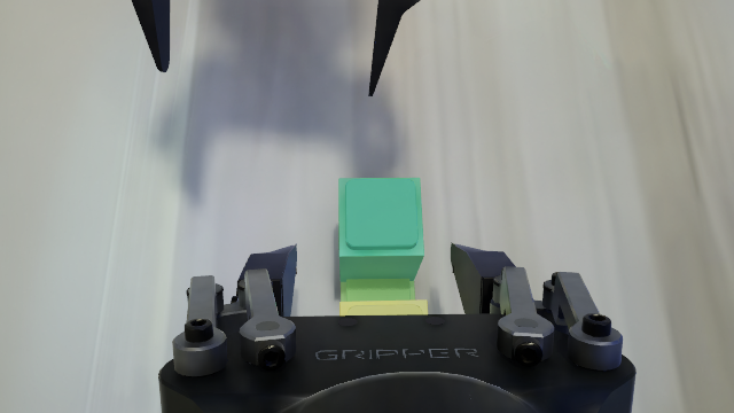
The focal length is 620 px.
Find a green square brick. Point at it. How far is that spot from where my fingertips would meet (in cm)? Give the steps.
Where the fingertips would meet: pixel (372, 247), depth ~ 23.7 cm
Green square brick: pixel (374, 212), depth ~ 22.9 cm
Forward = object depth - fingertip depth = 22.9 - 23.7 = -0.8 cm
Right of the fingertips ~ 0.1 cm
Down from the fingertips ~ -1.3 cm
Total distance = sqrt(forward**2 + right**2 + down**2) = sqrt((-0.8)**2 + 0.1**2 + (-1.3)**2) = 1.5 cm
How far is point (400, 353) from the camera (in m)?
0.13
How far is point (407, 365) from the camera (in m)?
0.12
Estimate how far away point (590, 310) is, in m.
0.13
